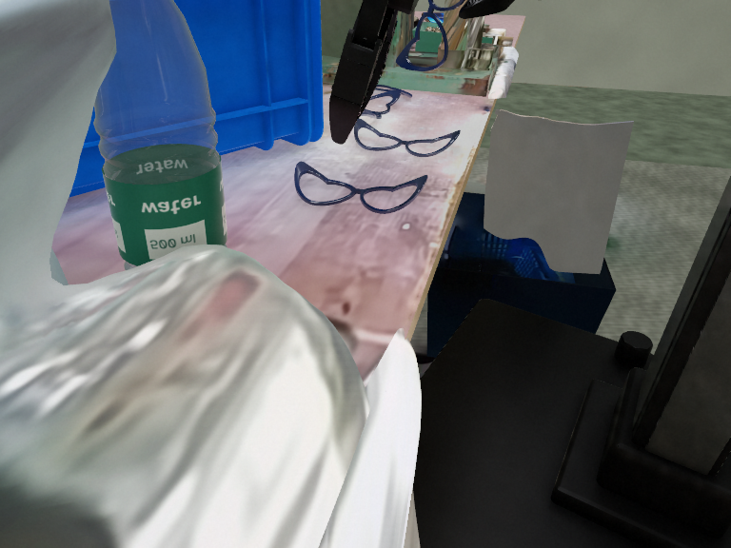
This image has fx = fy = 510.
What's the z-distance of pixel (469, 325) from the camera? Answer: The depth is 39.9 inches.
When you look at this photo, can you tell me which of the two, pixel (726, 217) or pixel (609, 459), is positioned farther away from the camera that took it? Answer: Looks like pixel (609, 459).
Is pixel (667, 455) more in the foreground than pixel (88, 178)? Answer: Nope.
